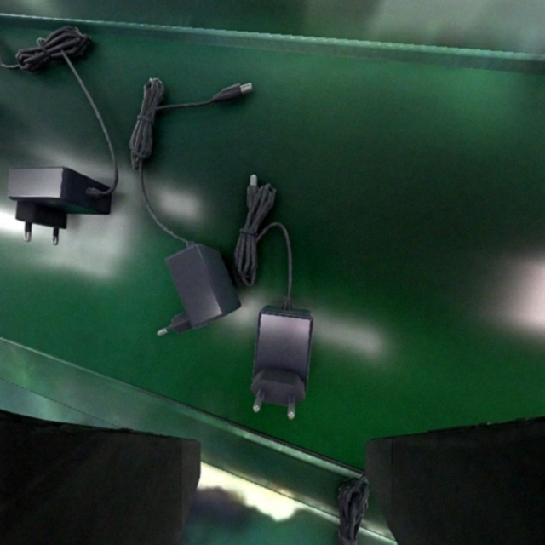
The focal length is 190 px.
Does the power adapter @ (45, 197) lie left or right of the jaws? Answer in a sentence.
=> The lateral correction needed for the power adapter @ (45, 197) is to the left.
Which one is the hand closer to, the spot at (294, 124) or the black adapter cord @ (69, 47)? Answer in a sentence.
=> Given the spot at (294, 124) and the black adapter cord @ (69, 47), the closer one to the gripper is the spot at (294, 124).
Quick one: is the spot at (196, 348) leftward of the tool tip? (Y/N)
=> Y.
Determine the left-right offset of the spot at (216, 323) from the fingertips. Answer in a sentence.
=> The left/right displacement of the spot at (216, 323) relative to the tool tip is 52 millimeters to the left.
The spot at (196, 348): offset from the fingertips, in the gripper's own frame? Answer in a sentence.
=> The hand-frame displacement from the fingertips to the spot at (196, 348) is 71 millimeters to the left, 10 millimeters down and 106 millimeters forward.
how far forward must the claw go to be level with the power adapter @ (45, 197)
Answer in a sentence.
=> The axial distance from the jaws to the power adapter @ (45, 197) is 80 millimeters.
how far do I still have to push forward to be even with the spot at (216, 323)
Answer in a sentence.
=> For the fingertips to be even with the spot at (216, 323), the arm must advance 104 millimeters.
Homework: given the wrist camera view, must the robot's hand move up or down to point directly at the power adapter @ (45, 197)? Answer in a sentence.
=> The gripper, to aim squarely at the power adapter @ (45, 197), must move in the image up.
